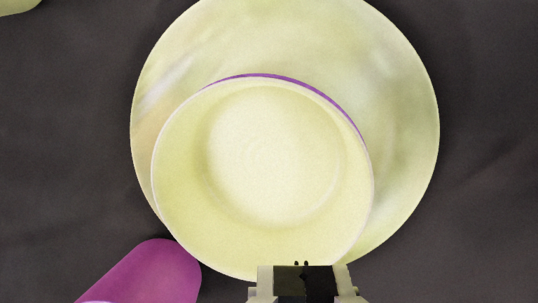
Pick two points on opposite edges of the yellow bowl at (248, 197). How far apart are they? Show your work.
Actual size ~ 11.8 cm
Edges: (154, 200), (367, 152)
Apparent size = sqrt((367 - 154)**2 + (200 - 152)**2) = 218 px
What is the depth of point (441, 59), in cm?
23.2
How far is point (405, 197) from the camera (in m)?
0.247
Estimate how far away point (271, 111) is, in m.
0.238
